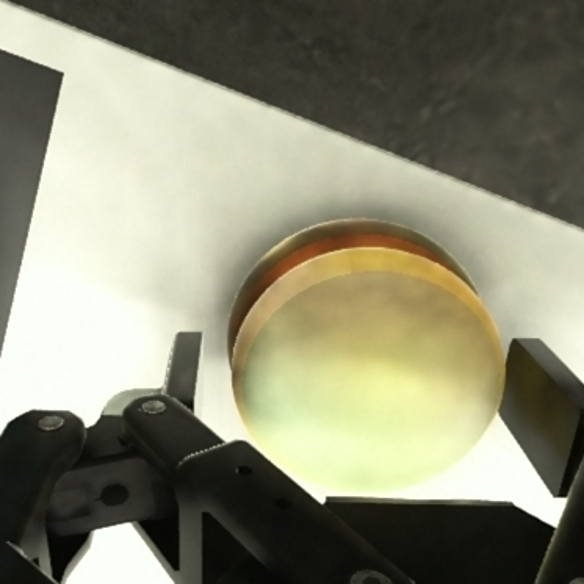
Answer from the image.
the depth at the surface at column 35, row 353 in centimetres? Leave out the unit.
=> 18
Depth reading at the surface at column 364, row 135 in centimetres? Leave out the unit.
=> 95
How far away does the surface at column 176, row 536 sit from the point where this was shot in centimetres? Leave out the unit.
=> 12
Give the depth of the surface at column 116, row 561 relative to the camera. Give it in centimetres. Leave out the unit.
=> 20
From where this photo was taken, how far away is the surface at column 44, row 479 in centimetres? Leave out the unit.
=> 10
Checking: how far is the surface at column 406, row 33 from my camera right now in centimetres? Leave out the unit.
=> 91
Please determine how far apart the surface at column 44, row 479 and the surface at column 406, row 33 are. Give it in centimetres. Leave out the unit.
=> 90
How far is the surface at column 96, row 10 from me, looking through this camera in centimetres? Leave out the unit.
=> 87
